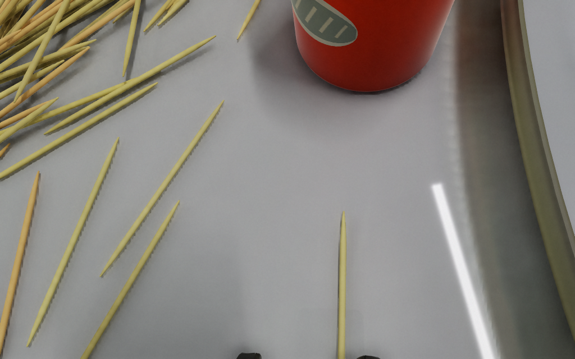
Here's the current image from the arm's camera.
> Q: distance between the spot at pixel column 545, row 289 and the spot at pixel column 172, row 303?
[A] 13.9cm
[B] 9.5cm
B
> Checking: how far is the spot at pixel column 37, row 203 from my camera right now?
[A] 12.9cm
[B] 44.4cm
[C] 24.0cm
A
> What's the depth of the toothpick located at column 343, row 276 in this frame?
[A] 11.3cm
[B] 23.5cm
A
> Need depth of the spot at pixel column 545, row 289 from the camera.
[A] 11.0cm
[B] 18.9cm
A
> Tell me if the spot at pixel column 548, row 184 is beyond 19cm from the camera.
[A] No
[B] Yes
A
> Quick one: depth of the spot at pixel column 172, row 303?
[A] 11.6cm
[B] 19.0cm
A
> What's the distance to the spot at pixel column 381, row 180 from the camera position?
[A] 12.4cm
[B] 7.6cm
A
